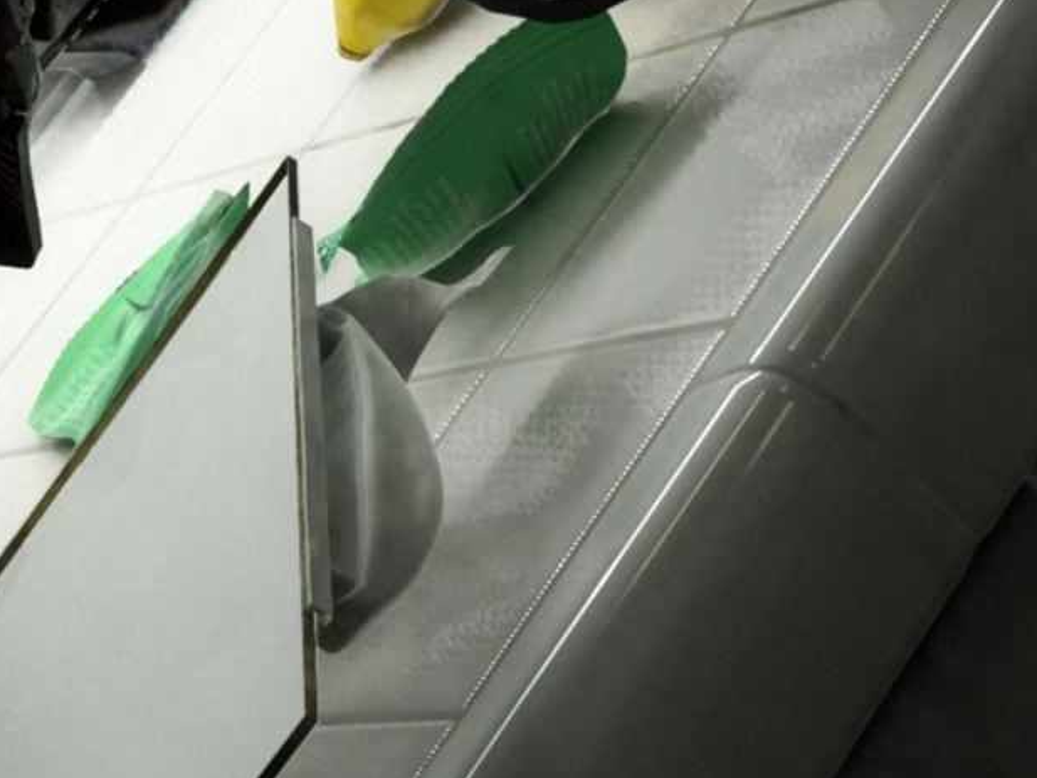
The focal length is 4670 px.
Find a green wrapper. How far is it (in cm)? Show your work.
Location: (488, 150)
Endpoints: (359, 266), (610, 15)
Apparent span = √((610 − 359)² + (266 − 15)²) = 355 px
Actual span ≈ 8.8 cm
Distance = focal length × actual span / apparent span = 4670 × 8.8 / 355 = 115.8 cm
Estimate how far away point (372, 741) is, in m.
1.006
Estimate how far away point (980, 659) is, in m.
1.009
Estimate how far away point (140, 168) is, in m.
1.466
